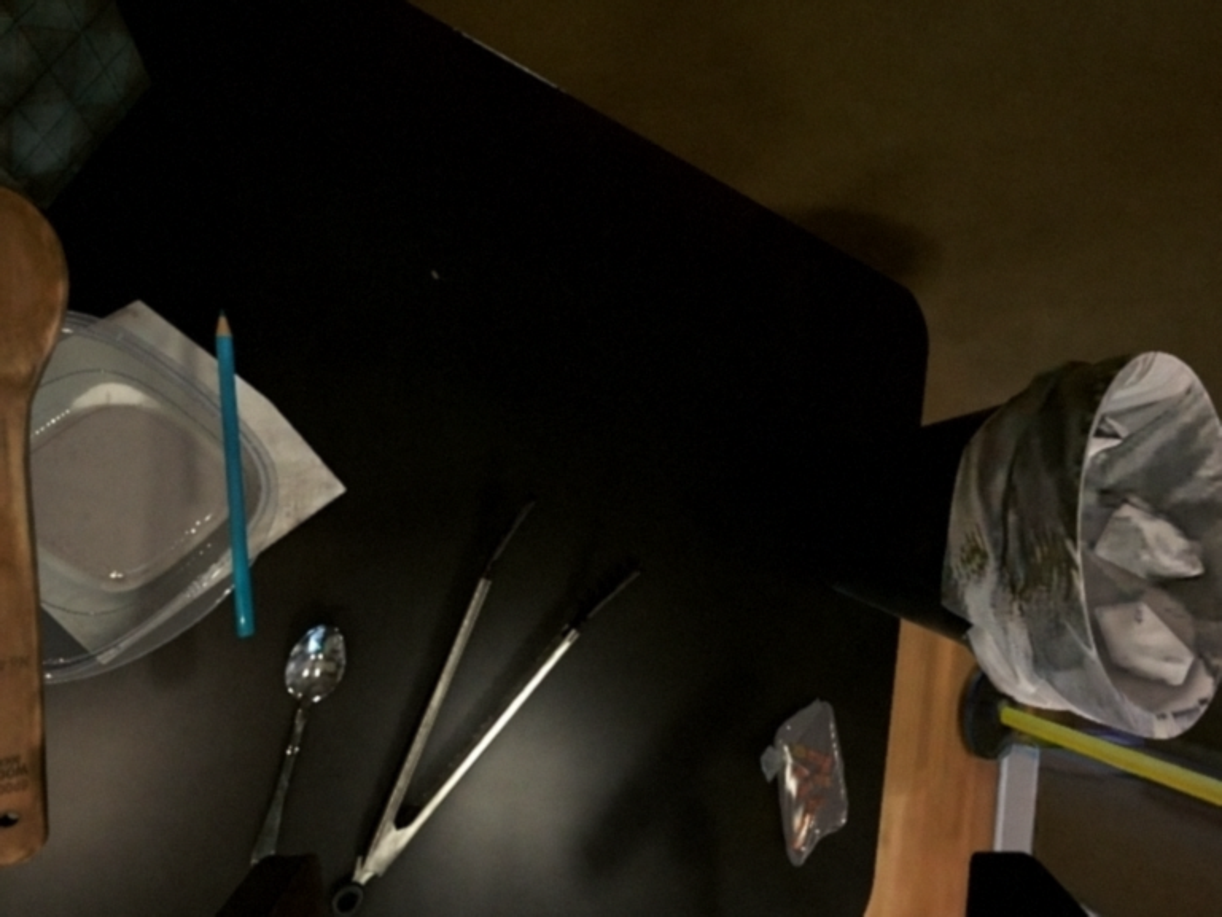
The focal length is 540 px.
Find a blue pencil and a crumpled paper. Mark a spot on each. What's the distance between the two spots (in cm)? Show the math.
Blue pencil: at (228, 390), depth ≈ 28.2 cm
Crumpled paper: at (1127, 538), depth ≈ 47.6 cm
Gap in the image plane ≈ 66.7 cm
Depth gap = 47.6 - 28.2 = 19.4 cm
Total distance = √(gap in the image plane² + depth gap²) = √(66.7² + 19.4²) = 69.5 cm
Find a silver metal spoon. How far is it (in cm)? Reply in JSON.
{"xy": [307, 667], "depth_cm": 37.7}
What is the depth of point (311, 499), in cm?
37.9
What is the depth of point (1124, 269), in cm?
59.0
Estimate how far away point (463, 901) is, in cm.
42.1
